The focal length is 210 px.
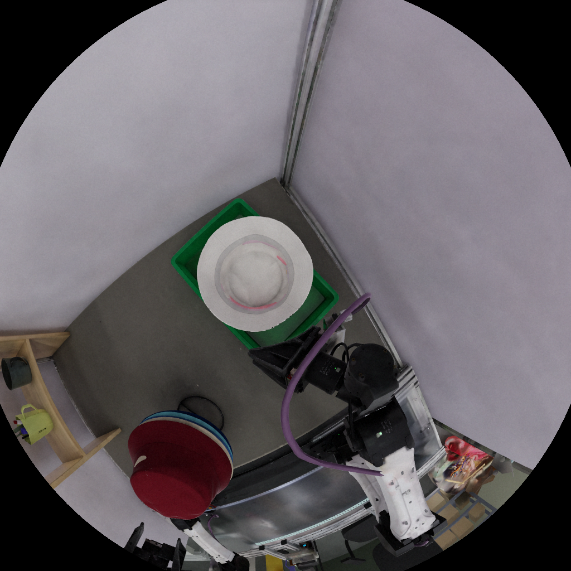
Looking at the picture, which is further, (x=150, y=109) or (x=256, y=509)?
(x=256, y=509)

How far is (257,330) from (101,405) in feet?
2.233

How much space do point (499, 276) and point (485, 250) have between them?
1.81 inches

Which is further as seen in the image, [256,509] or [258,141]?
[256,509]

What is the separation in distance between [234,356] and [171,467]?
340 mm

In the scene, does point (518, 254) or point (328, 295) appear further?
point (328, 295)

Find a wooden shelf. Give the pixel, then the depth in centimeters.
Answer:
[55,338], 40.5 centimeters

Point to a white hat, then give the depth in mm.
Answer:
[233,266], 531 mm

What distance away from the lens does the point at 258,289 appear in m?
0.533

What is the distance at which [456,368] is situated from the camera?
1.210 feet

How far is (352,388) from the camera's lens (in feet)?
0.780

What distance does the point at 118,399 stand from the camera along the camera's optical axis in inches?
18.84

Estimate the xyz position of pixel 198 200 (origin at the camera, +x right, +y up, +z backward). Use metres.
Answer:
(-0.234, 0.228, -0.507)

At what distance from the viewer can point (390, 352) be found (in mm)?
631

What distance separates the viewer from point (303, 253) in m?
0.445

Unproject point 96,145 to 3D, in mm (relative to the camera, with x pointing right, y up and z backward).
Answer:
(-283, 210, -176)

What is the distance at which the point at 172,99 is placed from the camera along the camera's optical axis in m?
0.201

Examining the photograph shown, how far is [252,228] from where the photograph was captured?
17.89 inches

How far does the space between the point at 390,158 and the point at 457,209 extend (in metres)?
0.136
